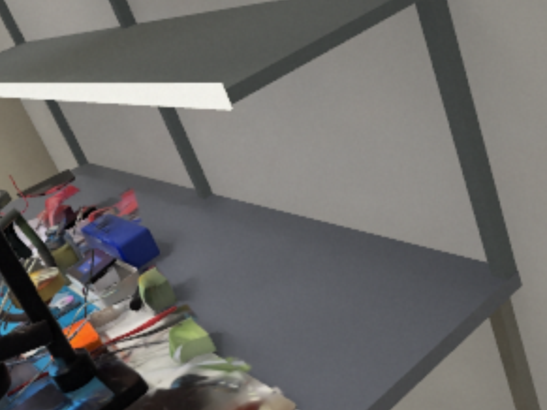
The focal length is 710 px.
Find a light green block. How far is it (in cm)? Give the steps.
Location: (181, 339)
Endpoints: (180, 321), (194, 357)
Size in pixels = √((194 - 180)² + (357 - 321)²) = 39 px
Real size ≈ 6.6 cm
Depth = focal length × real size / size in pixels = 710 × 6.6 / 39 = 120.2 cm
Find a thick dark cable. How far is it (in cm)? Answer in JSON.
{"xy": [19, 220], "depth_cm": 128.4}
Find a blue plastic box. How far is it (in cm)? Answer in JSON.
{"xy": [130, 241], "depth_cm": 154.5}
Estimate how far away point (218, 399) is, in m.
1.045
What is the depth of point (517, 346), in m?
1.143
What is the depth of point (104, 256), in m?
1.522
